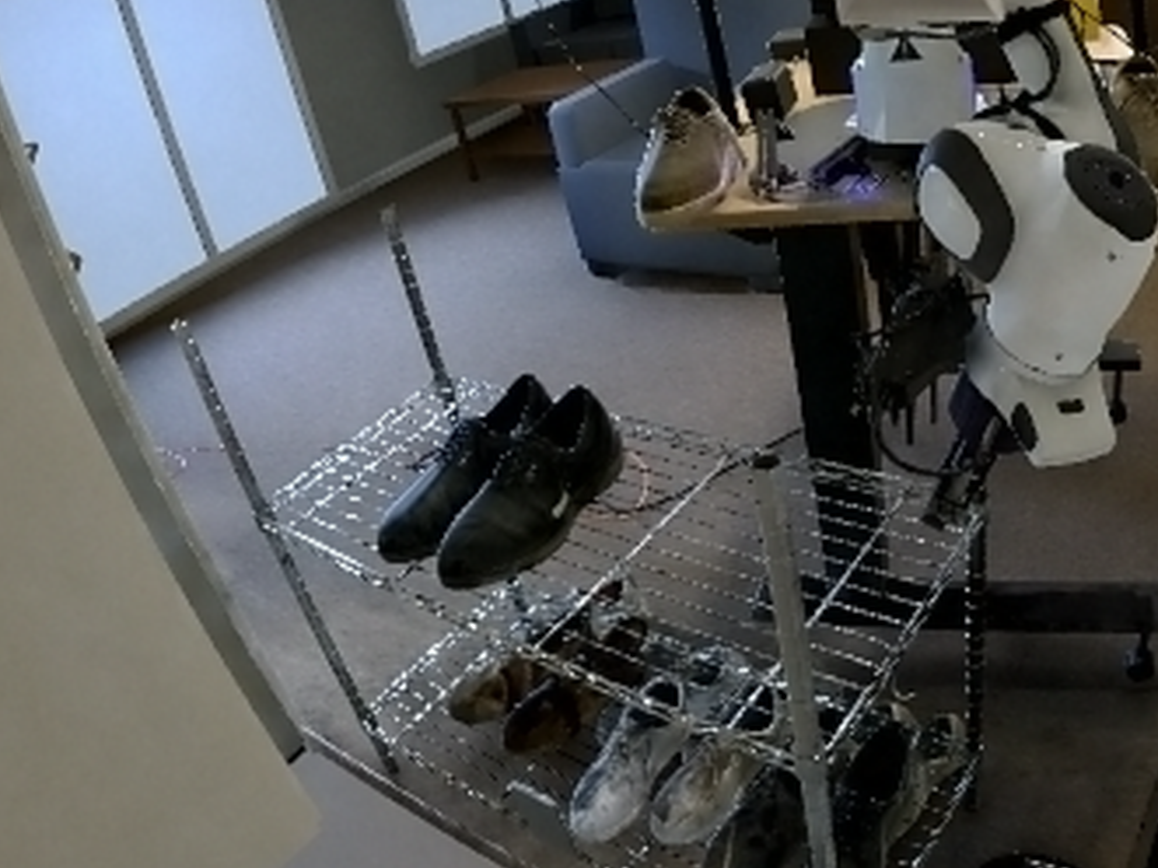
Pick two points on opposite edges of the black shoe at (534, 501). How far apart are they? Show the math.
Real size ≈ 11.0 cm
Endpoints: (497, 470), (569, 531)
Size in pixels = √((569 - 497)² + (531 - 470)²) = 94 px
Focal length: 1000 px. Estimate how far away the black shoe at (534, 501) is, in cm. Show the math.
Distance from the camera = focal length · real size / size in pixels = 1000 · 11.0 / 94 = 117.0 cm
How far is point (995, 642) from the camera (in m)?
1.586
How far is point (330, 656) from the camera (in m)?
1.495
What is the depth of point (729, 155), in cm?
124.8
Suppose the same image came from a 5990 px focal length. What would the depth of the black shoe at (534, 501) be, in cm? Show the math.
Distance from the camera = focal length · real size / size in pixels = 5990 · 11.0 / 94 = 701.0 cm
